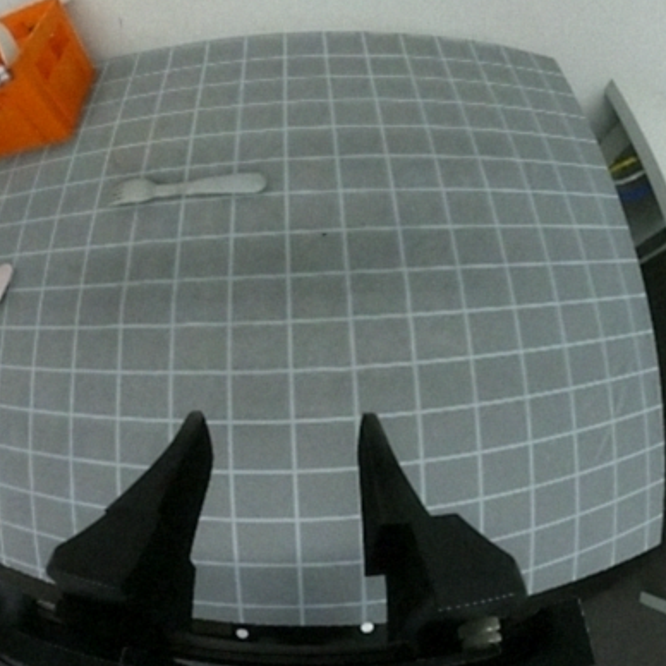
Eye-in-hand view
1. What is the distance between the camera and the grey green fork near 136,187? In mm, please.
The grey green fork near 136,187 sits about 315 mm away.
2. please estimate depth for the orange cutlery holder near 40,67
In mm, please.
Roughly 281 mm.
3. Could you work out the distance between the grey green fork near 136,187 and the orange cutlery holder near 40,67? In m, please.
approx 0.214 m
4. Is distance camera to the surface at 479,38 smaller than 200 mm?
No.
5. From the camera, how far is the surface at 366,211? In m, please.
Its depth is about 0.332 m.
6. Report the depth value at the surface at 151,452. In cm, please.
It's 28.3 cm away.
